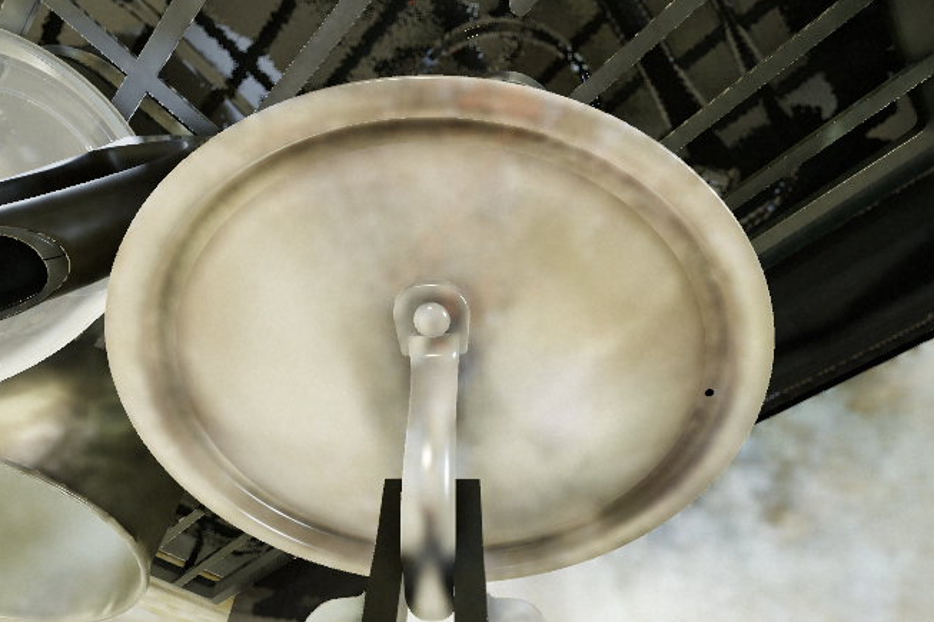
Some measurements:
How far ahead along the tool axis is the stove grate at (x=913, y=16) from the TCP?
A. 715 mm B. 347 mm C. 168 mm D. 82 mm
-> C
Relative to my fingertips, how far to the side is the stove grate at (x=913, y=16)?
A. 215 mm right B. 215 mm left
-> A
